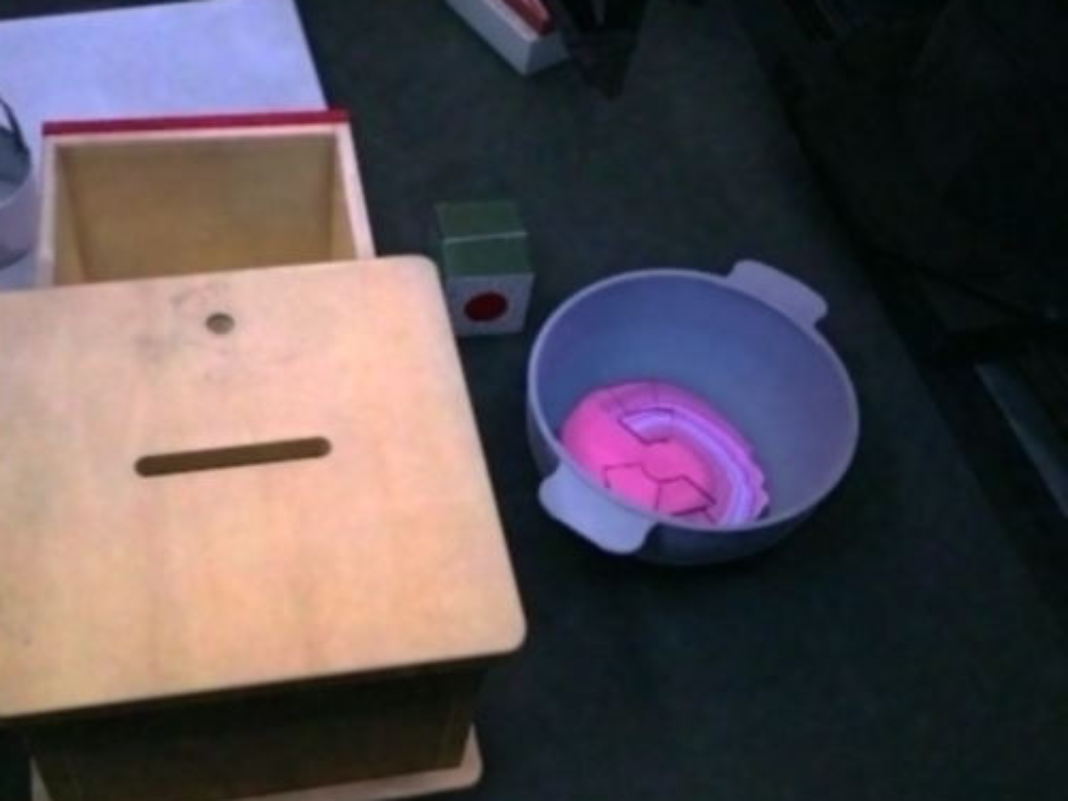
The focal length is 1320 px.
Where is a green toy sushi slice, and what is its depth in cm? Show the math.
Pixel: (457, 220)
Edges: (428, 237), (519, 211)
Apparent size = √((519 − 428)² + (237 − 211)²) = 95 px
Physical size ≈ 4.0 cm
Depth = focal length × physical size ÷ apparent size = 1320 × 4.0 ÷ 95 = 55.6 cm
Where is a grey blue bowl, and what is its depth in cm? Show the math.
Pixel: (802, 388)
Edges: (529, 431), (856, 398)
Apparent size = √((856 − 529)² + (431 − 398)²) = 329 px
Physical size ≈ 12.4 cm
Depth = focal length × physical size ÷ apparent size = 1320 × 12.4 ÷ 329 = 49.8 cm
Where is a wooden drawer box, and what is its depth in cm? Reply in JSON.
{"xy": [320, 640], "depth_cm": 36.1}
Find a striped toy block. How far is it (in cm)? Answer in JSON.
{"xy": [523, 56], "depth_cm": 65.2}
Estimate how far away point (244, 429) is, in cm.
39.8
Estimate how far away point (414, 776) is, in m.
0.45
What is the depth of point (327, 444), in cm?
39.9
